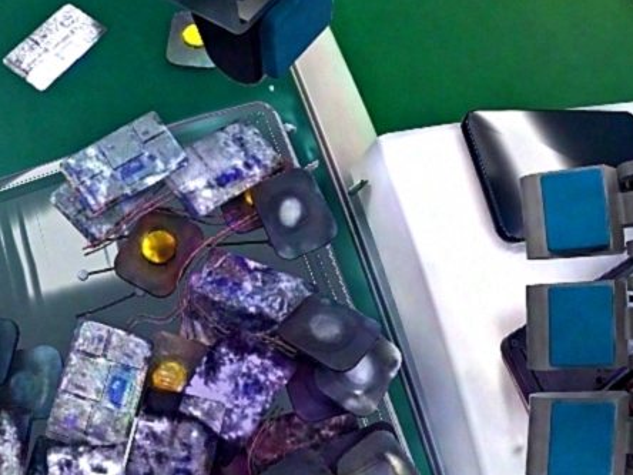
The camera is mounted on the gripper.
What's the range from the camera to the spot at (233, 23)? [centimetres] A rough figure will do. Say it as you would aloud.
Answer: Nine centimetres.
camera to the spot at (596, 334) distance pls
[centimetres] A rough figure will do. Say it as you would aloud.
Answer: Fourteen centimetres.
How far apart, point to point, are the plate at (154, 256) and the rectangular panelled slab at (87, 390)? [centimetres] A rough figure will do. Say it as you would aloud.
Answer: Eight centimetres.
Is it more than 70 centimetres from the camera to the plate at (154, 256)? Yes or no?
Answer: No.
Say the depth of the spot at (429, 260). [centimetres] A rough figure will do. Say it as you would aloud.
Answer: Twenty-nine centimetres.
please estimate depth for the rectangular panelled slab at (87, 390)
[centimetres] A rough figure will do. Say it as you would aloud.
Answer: Twenty-six centimetres.
